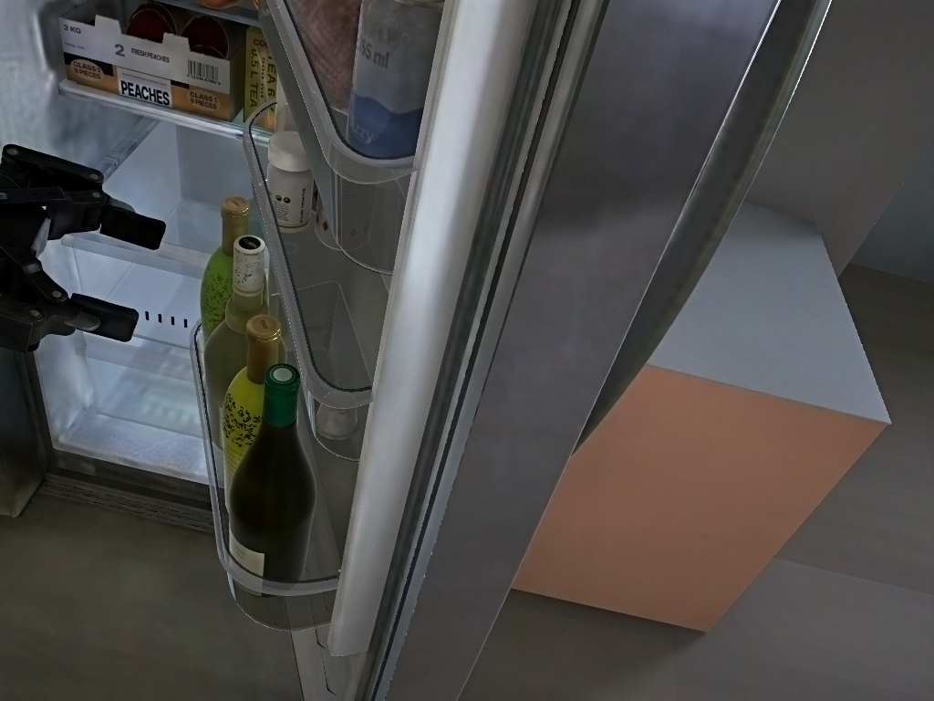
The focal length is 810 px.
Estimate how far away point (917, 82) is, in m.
1.389
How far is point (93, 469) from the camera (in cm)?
149.0
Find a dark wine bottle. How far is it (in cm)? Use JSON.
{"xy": [265, 480], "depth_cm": 68.6}
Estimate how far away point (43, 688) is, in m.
1.291
